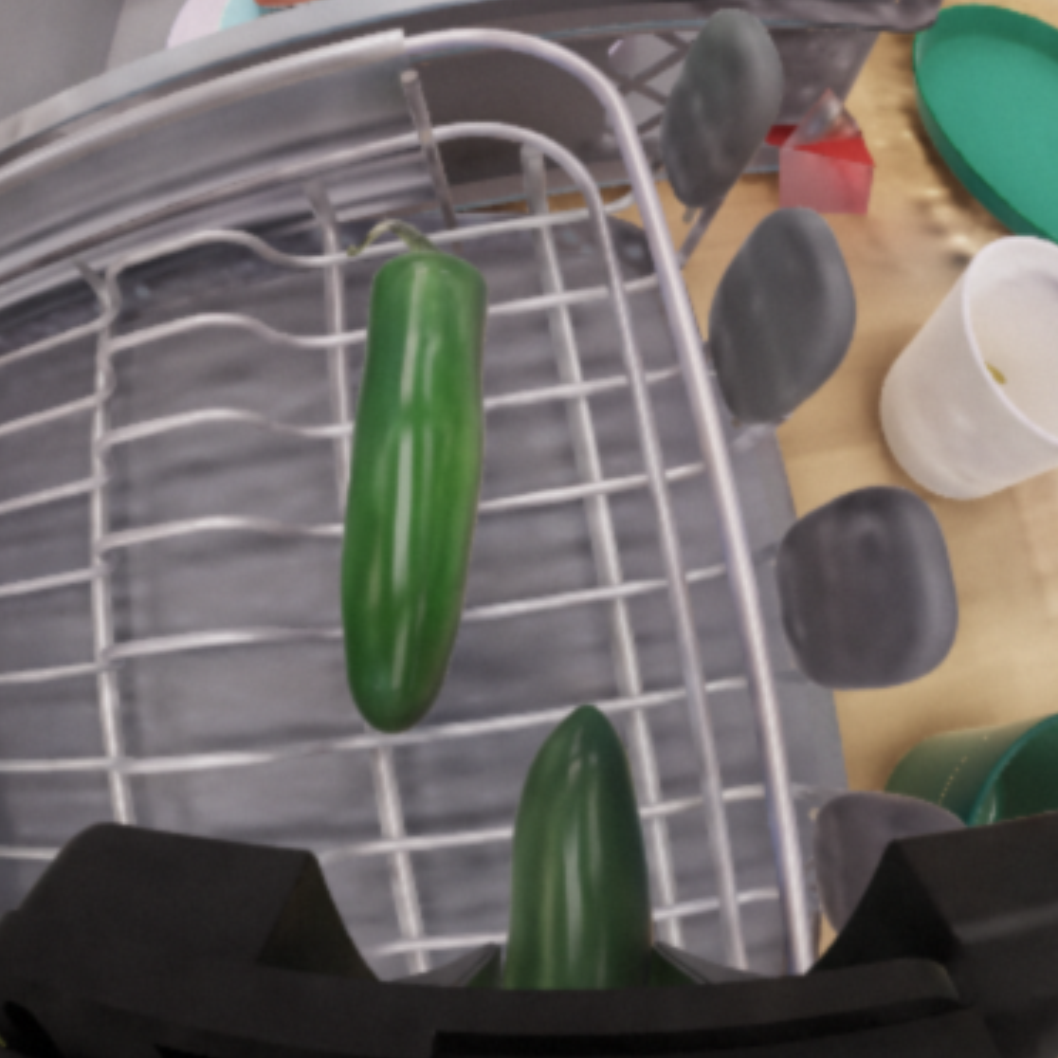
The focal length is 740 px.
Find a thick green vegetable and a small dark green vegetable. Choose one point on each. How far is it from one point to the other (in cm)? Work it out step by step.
Thick green vegetable: pixel (442, 473), depth ≈ 17.8 cm
Small dark green vegetable: pixel (564, 794), depth ≈ 12.7 cm
Difference across the image ≈ 6.8 cm
Depth difference = 17.8 - 12.7 = 5.1 cm
Total distance = √(difference across the image² + depth difference²) = √(6.8² + 5.1²) = 8.5 cm
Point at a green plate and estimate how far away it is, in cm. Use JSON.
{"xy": [1028, 103], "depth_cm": 29.7}
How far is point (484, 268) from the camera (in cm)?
25.6
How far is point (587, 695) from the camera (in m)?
0.22
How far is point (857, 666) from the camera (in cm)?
13.2
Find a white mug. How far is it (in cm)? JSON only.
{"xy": [1045, 351], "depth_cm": 22.6}
